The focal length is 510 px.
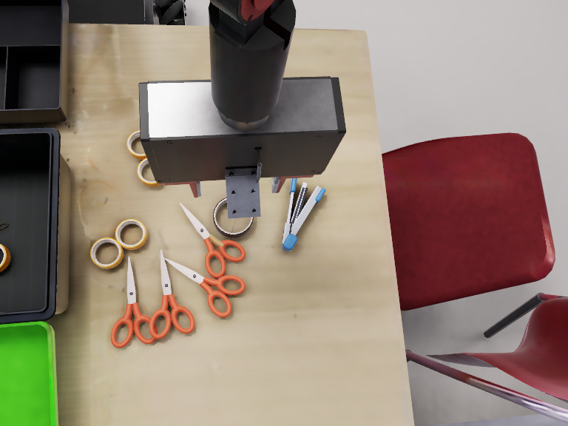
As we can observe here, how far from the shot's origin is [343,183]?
0.65 metres

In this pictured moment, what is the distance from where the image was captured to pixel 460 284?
94.8 centimetres

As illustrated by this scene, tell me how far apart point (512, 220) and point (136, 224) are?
2.425ft

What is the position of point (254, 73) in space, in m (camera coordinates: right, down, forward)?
(-0.016, -0.073, 0.266)

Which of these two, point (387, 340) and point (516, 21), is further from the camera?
point (516, 21)

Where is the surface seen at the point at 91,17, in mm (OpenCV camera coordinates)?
(-399, -405, 1051)

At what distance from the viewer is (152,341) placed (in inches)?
22.30

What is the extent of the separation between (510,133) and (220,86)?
3.014 feet

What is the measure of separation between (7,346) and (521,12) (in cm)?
165.8

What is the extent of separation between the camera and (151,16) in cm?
126.4

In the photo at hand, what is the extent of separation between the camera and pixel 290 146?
0.37 metres

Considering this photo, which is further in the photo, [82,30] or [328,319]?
[82,30]

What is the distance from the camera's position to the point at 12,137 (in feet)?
1.76

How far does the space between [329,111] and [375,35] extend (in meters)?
1.25

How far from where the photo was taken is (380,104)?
143.1cm

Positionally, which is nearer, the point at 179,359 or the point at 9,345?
the point at 9,345

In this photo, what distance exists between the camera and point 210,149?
35.8cm

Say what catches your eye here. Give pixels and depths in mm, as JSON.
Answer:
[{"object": "orange scissors", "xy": [167, 287], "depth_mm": 583}, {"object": "dark brown tape roll", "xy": [245, 231], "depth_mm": 605}]
